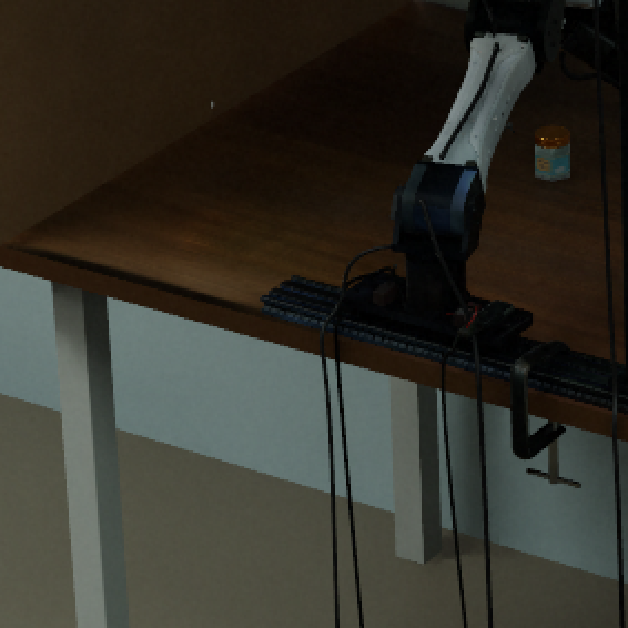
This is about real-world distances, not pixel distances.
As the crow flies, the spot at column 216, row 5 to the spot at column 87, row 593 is 0.69 m.
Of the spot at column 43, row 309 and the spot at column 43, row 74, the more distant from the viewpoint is the spot at column 43, row 309.
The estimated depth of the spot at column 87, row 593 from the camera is 5.14 m.
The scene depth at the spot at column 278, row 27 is 5.26 m.
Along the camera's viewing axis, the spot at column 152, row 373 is 6.02 m out.
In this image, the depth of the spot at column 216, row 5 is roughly 5.14 m.
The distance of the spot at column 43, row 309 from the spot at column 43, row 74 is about 1.23 m.
